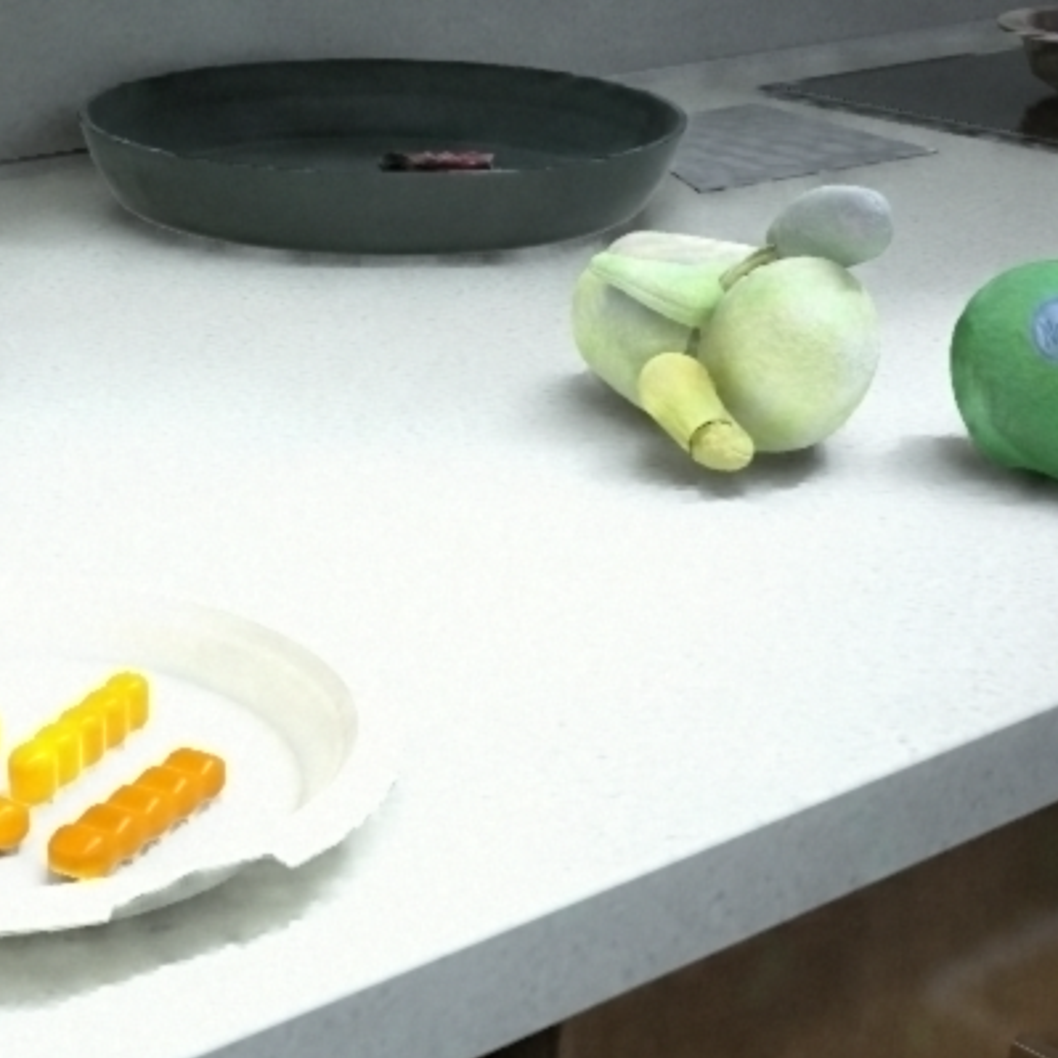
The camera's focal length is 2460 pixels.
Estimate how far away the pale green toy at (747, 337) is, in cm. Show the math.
True span ≈ 6.8 cm
Edges: (724, 241), (775, 450)
Span in the image = sqrt((775 - 724)^2 + (450 - 241)^2) = 215 px
Depth = focal length * true span / span in the image = 2460 * 6.8 / 215 = 77.8 cm
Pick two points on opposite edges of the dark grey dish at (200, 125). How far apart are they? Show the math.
True span ≈ 23.6 cm
Edges: (93, 157), (676, 157)
Span in the image = 676 - 93 = 583 px
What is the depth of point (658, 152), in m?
0.989
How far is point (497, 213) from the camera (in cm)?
95.0
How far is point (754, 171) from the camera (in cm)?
110.8
